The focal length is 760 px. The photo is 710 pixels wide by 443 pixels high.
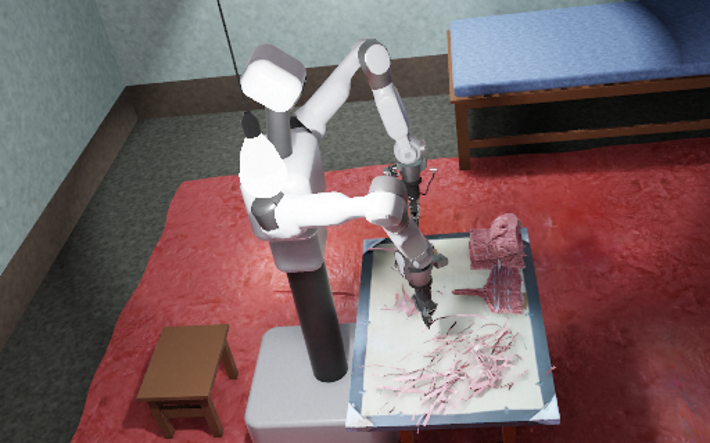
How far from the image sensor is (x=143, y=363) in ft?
10.713

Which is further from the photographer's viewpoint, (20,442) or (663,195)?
(663,195)

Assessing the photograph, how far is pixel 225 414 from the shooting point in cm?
298.4

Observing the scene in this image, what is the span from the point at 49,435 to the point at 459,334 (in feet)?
5.662

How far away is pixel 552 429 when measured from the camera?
2730mm

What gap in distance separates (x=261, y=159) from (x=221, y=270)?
84.41 inches

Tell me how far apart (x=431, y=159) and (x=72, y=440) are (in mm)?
2308

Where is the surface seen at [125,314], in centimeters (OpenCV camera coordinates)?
(-106.1, 43.3, 353.1)

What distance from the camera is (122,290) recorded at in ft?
12.106

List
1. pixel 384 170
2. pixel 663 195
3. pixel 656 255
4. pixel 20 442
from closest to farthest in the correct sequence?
pixel 384 170, pixel 20 442, pixel 656 255, pixel 663 195

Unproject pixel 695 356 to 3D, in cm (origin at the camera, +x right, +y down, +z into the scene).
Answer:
(129.6, 51.5, 290.8)

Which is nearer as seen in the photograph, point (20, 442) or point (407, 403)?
point (407, 403)

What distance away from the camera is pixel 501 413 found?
2.172m

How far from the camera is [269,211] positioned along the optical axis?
2.011 metres

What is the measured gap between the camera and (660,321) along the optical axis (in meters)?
3.069

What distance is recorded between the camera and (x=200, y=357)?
9.429 feet

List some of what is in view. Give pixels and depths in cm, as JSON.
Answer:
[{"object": "low stool", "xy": [193, 381], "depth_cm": 278.4}, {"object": "pink woven mat", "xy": [488, 263], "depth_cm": 267.9}]

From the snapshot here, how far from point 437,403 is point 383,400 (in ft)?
0.528
